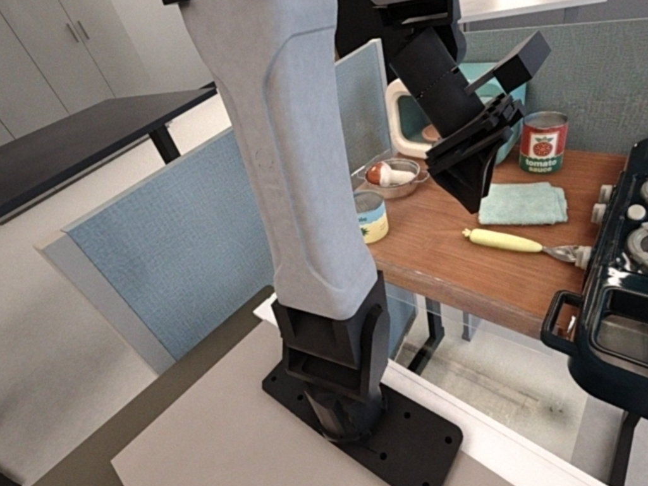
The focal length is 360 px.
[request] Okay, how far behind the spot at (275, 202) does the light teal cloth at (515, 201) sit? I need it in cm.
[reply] 30.1 cm
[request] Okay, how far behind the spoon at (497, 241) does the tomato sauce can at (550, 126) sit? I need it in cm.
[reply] 7.7 cm
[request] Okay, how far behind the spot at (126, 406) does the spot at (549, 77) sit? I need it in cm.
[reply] 12.6 cm
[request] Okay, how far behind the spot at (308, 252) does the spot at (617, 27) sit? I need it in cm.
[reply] 24.6 cm
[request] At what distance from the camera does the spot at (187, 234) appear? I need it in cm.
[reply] 47.2 cm
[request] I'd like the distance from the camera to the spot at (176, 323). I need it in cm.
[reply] 48.4 cm
